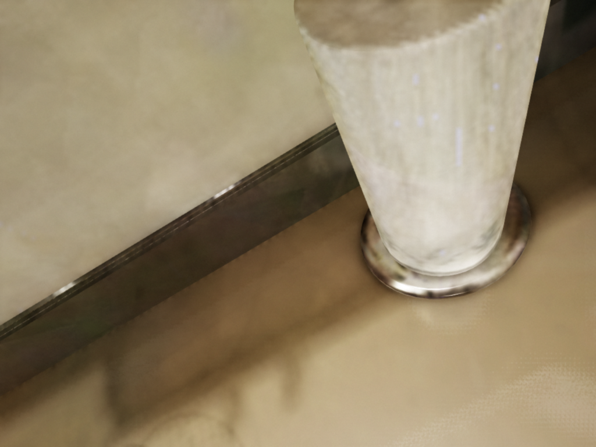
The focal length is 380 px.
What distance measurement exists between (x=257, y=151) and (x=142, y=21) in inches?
6.78

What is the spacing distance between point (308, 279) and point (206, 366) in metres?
0.17

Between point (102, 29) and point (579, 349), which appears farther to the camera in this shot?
point (579, 349)

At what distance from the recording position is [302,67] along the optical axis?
0.36m

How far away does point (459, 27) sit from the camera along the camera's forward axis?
158 mm

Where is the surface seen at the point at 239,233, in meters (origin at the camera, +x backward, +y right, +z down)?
(-0.496, -0.077, 0.013)

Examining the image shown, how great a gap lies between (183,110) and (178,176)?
0.08 meters

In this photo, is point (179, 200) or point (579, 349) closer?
point (579, 349)

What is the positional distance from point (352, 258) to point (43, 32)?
36.2 centimetres

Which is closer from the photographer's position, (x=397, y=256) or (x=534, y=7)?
(x=534, y=7)

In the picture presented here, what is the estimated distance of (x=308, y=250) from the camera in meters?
0.49

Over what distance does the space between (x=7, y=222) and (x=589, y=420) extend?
0.56m

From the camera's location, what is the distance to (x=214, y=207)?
1.482 ft

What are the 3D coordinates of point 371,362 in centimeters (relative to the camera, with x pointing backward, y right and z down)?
(-40.1, 7.9, 14.8)

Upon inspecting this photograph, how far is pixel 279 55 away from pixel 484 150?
205 mm

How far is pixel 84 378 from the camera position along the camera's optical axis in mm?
527

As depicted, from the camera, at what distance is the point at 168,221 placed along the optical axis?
454mm

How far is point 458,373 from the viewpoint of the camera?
1.208ft

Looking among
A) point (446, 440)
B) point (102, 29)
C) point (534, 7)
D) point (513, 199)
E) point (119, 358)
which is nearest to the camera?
point (534, 7)

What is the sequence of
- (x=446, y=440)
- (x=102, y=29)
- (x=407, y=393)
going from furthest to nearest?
(x=407, y=393) → (x=446, y=440) → (x=102, y=29)

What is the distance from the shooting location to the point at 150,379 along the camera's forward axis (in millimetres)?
489

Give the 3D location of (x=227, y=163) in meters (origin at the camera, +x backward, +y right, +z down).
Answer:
(-0.419, -0.079, -0.067)

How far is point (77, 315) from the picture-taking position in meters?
0.50
